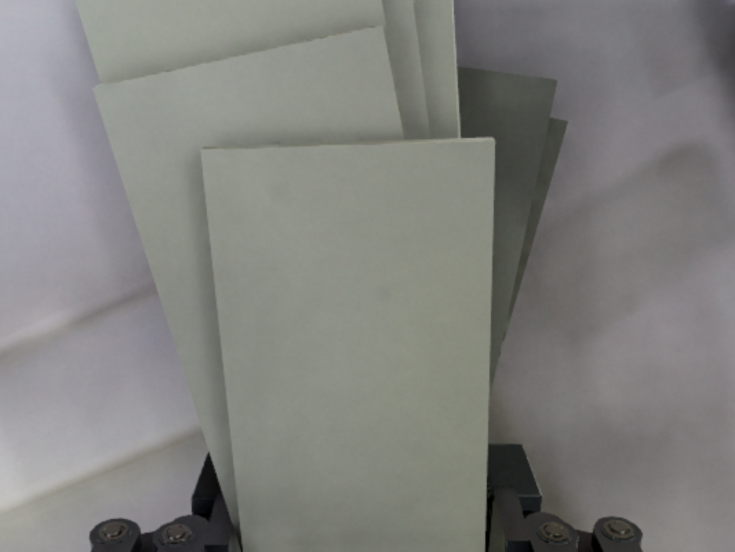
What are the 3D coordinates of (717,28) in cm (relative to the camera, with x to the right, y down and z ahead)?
(5.8, -4.1, 13.9)

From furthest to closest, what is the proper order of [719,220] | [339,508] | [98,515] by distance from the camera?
[98,515]
[719,220]
[339,508]

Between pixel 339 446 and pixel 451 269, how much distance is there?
0.032 metres

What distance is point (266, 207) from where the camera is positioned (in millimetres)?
111

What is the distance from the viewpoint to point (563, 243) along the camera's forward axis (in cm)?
15.3

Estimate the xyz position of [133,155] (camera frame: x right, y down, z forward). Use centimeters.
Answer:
(-3.1, -1.6, 11.1)

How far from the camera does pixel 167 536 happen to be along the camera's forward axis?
0.129 meters

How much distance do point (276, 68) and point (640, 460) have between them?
0.113 metres

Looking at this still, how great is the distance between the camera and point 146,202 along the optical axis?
113 millimetres

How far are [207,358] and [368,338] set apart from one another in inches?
0.95

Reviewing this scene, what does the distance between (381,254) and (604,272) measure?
0.194 ft

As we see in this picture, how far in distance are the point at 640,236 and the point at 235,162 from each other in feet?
0.264

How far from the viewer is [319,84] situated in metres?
0.108

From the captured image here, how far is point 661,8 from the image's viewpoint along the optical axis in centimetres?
13.8

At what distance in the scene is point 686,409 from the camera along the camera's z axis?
0.544 feet

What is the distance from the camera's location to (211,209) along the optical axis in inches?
4.39

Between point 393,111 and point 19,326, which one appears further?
point 19,326

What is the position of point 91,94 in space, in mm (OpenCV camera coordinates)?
(-47, -31, 143)

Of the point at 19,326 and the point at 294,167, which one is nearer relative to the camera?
the point at 294,167

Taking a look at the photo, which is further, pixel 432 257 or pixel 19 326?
pixel 19 326

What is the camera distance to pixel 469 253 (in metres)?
0.114

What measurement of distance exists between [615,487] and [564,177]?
6.8 cm

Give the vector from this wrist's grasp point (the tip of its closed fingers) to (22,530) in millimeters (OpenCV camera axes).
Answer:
(-73, 16, 16)

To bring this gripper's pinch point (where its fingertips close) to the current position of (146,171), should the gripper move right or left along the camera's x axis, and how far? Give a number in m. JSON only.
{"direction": "left", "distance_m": 0.029}

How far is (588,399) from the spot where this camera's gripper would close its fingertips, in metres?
0.046

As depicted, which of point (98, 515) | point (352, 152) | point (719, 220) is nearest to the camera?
point (352, 152)
